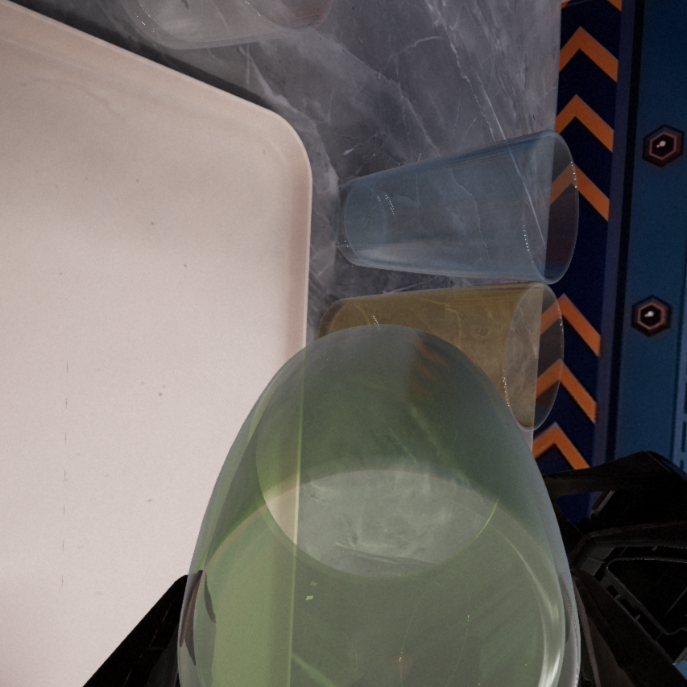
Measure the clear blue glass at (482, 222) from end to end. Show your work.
Actual size: about 15.3 cm
Opposite edges: (344, 255), (579, 199)
Apparent size = sqrt((579 - 344)^2 + (255 - 199)^2) = 242 px
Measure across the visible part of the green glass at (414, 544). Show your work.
Actual size: about 4.9 cm
Opposite edges: (195, 544), (563, 544)
Apparent size = 563 - 195 = 368 px
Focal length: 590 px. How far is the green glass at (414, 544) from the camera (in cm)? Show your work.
Distance = focal length * actual size / apparent size = 590 * 4.9 / 368 = 7.9 cm
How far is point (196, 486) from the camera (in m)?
0.319
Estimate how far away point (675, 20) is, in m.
0.675
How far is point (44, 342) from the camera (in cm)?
25.1
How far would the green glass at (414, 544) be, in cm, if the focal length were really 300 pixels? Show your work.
Distance = focal length * actual size / apparent size = 300 * 4.9 / 368 = 4.0 cm
